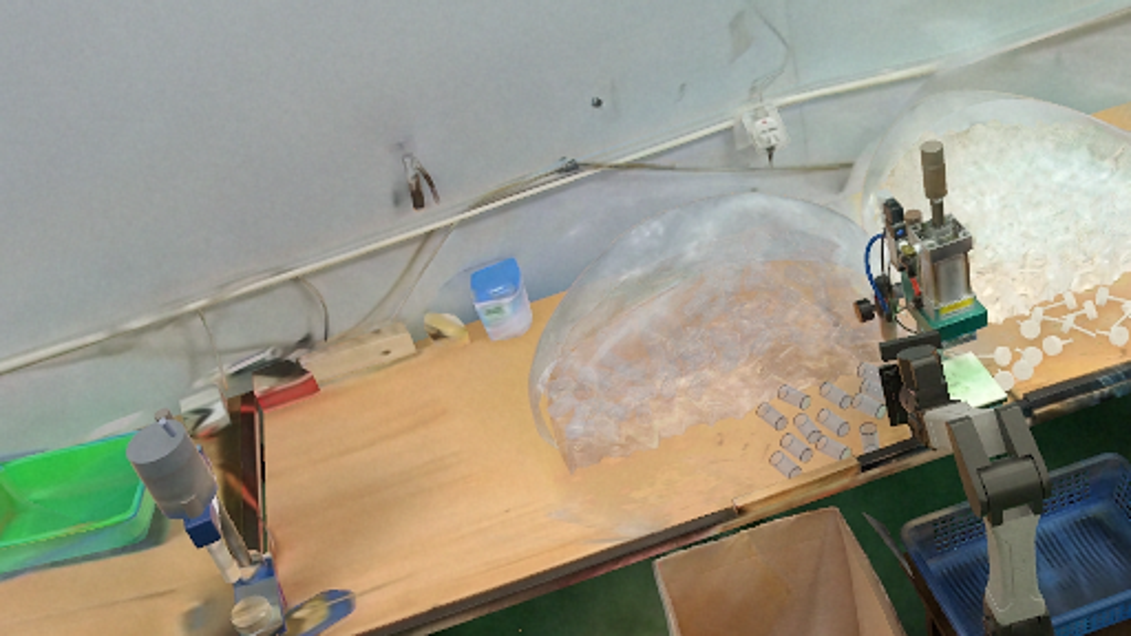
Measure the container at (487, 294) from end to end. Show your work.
Physical size ~ 15.5 cm
Edges: (489, 267), (513, 337)
Size in pixels = sqrt((513 - 489)**2 + (337 - 267)**2) = 74 px
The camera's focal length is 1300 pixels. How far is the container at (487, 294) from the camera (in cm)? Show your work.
Depth = focal length * physical size / size in pixels = 1300 * 15.5 / 74 = 272.3 cm
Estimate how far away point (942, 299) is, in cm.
209.3
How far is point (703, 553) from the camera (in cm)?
223.1
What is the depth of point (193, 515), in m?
2.025
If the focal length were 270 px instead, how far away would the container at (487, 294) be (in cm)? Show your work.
Depth = focal length * physical size / size in pixels = 270 * 15.5 / 74 = 56.6 cm
